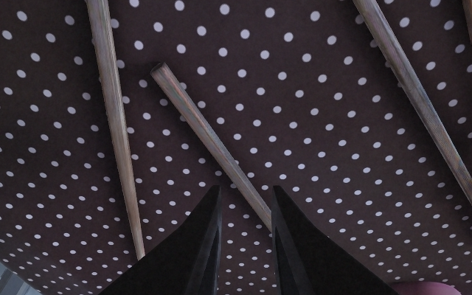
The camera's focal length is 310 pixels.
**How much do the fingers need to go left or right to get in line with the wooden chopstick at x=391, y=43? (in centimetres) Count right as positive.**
5.5

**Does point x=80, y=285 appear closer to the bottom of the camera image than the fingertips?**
yes

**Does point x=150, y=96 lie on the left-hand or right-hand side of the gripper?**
left

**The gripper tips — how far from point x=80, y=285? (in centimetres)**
18.7

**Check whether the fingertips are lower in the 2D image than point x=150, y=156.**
yes

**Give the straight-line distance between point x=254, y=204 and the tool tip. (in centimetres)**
5.8

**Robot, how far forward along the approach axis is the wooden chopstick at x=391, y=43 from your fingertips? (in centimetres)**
3.6

